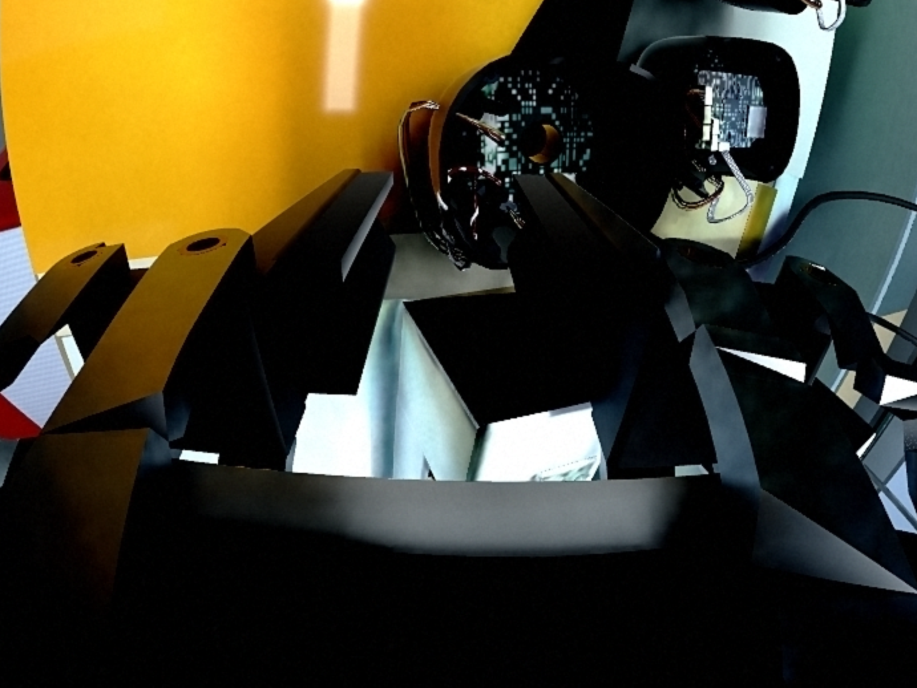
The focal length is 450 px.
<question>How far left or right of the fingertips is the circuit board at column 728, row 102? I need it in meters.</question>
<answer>Right 0.121 m</answer>
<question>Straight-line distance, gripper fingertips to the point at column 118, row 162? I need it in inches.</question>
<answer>4.6 in</answer>
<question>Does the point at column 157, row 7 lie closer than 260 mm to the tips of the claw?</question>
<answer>Yep</answer>
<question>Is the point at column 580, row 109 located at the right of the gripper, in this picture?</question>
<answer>Yep</answer>
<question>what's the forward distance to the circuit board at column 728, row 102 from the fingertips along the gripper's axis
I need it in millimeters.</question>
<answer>86 mm</answer>
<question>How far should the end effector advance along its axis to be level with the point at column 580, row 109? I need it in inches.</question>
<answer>2.9 in</answer>
